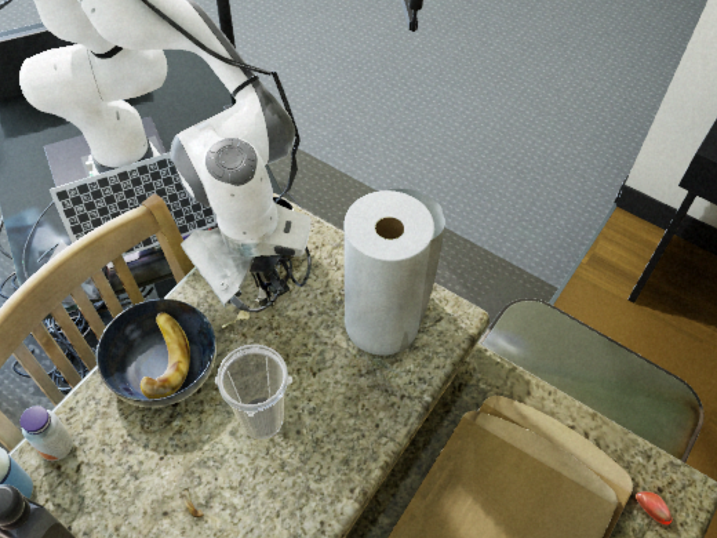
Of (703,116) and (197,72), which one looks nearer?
(197,72)

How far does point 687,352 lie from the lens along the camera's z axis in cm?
240.9

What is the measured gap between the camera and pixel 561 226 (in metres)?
2.688

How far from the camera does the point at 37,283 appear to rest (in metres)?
1.291

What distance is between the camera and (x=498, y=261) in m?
2.601

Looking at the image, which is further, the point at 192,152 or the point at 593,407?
the point at 593,407

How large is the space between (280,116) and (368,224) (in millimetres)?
200

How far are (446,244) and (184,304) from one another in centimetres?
148.8

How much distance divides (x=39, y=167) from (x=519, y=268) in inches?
59.76

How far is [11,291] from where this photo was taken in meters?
2.509

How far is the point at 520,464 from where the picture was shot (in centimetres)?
127.9

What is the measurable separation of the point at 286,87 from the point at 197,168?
2.090 meters

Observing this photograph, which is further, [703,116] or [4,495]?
[703,116]

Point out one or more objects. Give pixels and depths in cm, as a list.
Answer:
- ripe banana (171, 338): 126.3 cm
- clear plastic container (258, 391): 121.8 cm
- white paper towel roll (388, 317): 119.4 cm

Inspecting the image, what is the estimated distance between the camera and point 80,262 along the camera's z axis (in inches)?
52.80

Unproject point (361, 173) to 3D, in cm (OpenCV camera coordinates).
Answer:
(1.3, -35.1, 281.8)

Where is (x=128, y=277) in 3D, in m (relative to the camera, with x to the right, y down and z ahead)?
(-0.428, 0.017, 1.449)

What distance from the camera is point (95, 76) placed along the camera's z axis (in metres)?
1.370
